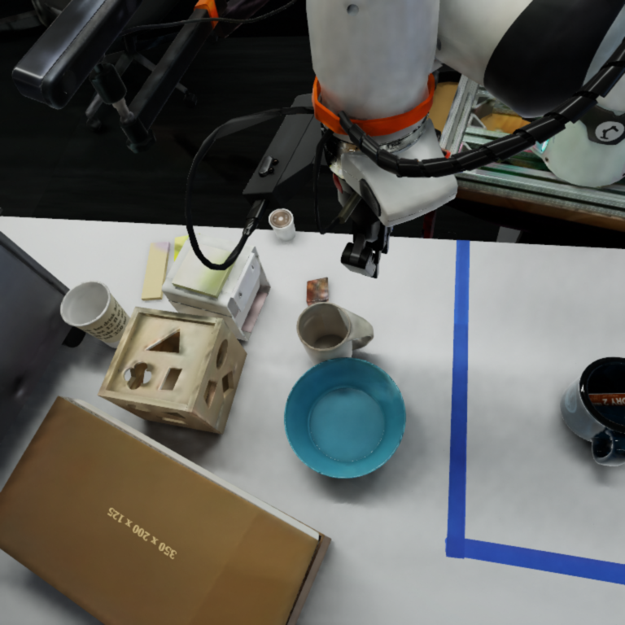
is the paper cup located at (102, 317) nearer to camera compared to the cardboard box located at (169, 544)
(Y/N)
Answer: N
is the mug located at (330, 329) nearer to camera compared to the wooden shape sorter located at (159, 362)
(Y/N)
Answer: N
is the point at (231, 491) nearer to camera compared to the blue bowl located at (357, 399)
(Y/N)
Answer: Y
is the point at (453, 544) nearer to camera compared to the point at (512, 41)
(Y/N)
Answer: N
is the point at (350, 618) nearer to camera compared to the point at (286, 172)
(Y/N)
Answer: N
